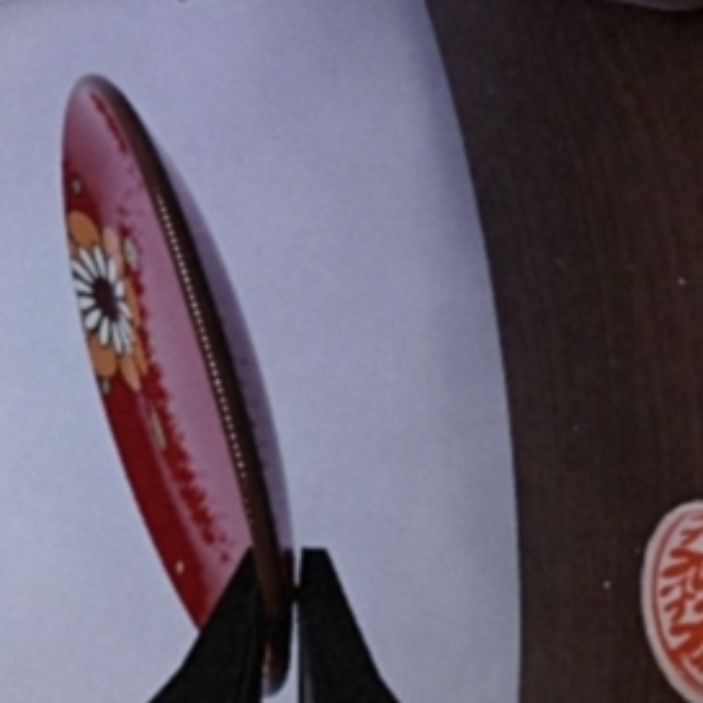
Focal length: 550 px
* **line length pixel x=320, y=642 to the red plate at x=153, y=256:** 3.7 in.
* **pixel x=68, y=639 vs pixel x=688, y=269 depth delta:** 7.7 in.
* **pixel x=240, y=369/the red plate at x=153, y=256 closer to camera:** Pixel x=240, y=369.
* **camera proximity pixel x=395, y=202 vs pixel x=320, y=642:** Pixel x=320, y=642.
